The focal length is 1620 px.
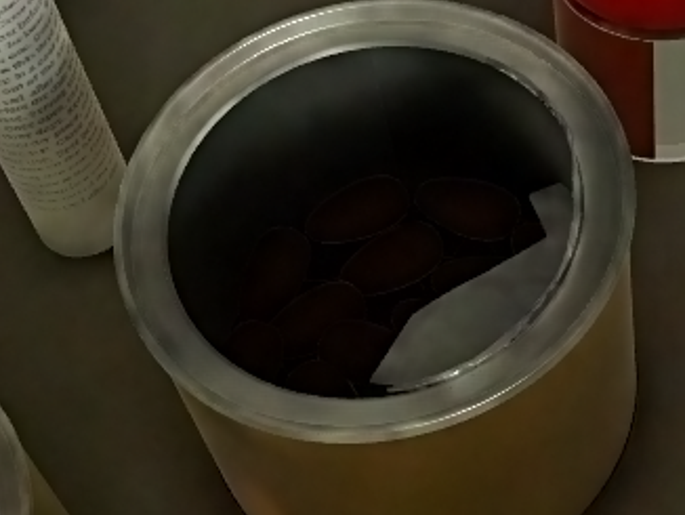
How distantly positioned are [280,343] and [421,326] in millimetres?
30

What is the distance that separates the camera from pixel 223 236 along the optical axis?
313 millimetres

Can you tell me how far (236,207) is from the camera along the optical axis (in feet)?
1.024

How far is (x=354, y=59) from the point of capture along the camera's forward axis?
29.8 cm

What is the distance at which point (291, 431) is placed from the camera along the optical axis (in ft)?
0.795

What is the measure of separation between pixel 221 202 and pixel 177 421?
46 mm

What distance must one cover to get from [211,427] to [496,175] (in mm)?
87

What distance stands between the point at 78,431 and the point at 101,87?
89mm

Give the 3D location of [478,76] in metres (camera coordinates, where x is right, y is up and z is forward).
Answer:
(0.025, 0.033, 0.296)

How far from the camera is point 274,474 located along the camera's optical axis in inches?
10.39

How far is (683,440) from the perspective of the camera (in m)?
0.301

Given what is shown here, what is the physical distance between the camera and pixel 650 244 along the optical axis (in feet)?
1.070

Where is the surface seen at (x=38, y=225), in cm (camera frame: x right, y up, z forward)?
(-6.3, 0.7, 34.1)

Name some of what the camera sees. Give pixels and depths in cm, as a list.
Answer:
- open cylindrical container (391, 257): 31.2 cm
- white tube (68, 162): 32.2 cm

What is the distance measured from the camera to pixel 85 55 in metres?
0.381
